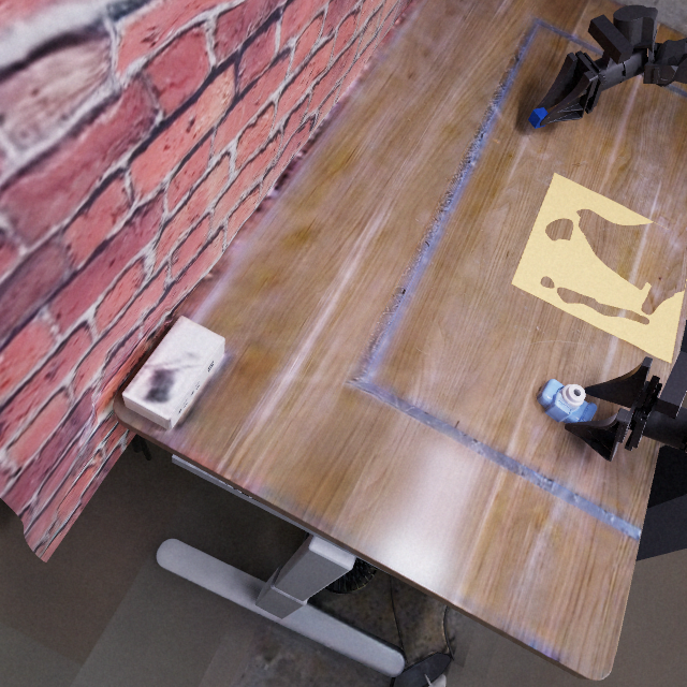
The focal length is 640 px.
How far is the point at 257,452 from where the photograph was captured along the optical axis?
34.28 inches

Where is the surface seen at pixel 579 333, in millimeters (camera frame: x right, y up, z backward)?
(397, 17, -1078)

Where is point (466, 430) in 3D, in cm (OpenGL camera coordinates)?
(18.3, -13.0, -95.1)

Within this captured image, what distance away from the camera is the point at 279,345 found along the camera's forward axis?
952 millimetres

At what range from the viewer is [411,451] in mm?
918

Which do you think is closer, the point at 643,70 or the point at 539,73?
the point at 643,70

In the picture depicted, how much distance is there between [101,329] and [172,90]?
0.901 feet

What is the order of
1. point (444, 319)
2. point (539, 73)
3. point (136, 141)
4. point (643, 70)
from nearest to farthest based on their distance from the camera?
point (136, 141), point (444, 319), point (643, 70), point (539, 73)

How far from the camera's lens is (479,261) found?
3.624 feet

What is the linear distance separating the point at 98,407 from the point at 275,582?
0.576 meters

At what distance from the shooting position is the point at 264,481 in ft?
2.805

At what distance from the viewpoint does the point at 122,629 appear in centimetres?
150.4

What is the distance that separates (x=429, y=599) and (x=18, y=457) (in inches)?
49.88

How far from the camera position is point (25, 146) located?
1.572ft

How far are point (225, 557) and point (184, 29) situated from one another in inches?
52.52

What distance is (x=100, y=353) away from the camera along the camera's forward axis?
2.516 ft

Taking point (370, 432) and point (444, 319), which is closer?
point (370, 432)
